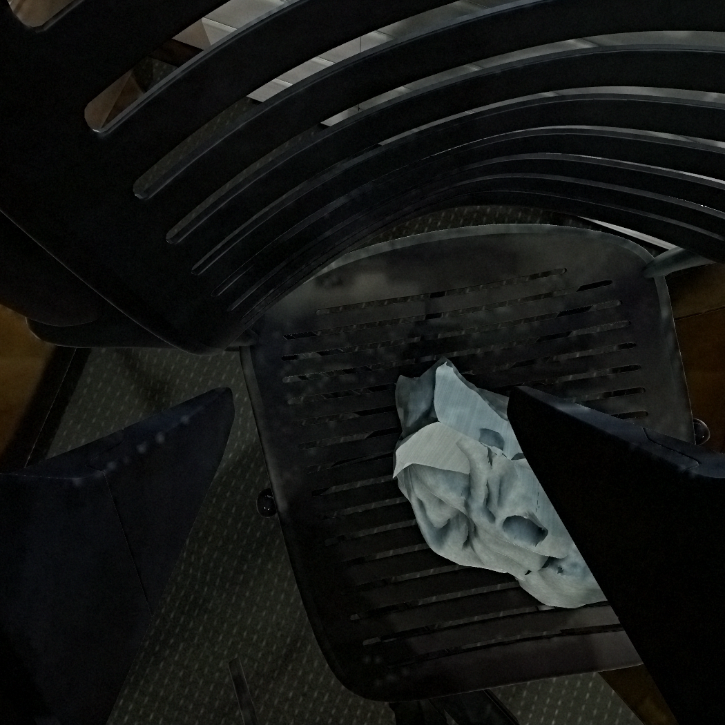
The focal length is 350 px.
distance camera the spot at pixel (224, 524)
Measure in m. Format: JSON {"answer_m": 0.812}
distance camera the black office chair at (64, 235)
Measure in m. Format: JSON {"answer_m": 0.120}
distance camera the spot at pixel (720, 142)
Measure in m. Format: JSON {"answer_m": 0.521}
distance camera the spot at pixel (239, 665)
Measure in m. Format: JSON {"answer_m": 0.474}
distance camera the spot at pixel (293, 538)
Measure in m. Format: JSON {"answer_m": 0.360}
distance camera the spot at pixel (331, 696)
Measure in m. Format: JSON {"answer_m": 0.784}
